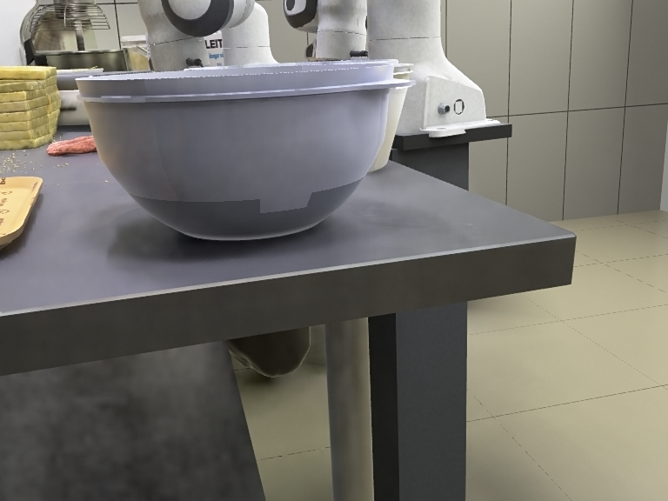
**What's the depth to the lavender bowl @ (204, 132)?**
465 mm

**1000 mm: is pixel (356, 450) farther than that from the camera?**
no

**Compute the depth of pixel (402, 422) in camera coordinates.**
1137 mm

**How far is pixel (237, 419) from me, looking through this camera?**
1469 mm

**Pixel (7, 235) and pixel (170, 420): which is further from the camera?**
pixel (170, 420)

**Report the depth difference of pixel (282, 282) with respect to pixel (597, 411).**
-1417 mm

